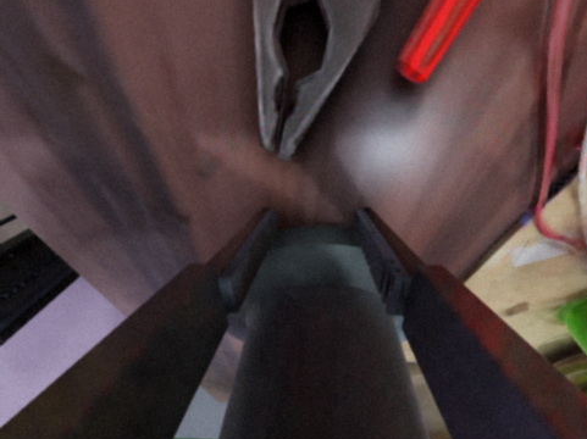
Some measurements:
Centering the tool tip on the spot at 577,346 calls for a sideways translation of 26 cm right.
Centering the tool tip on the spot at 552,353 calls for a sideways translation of 24 cm right.
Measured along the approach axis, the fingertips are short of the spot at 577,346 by 4 cm.
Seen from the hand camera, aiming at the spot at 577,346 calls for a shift down.
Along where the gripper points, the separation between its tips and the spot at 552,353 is 5 cm.
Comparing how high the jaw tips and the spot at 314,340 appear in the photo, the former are higher.
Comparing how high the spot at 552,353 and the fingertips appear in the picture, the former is lower.
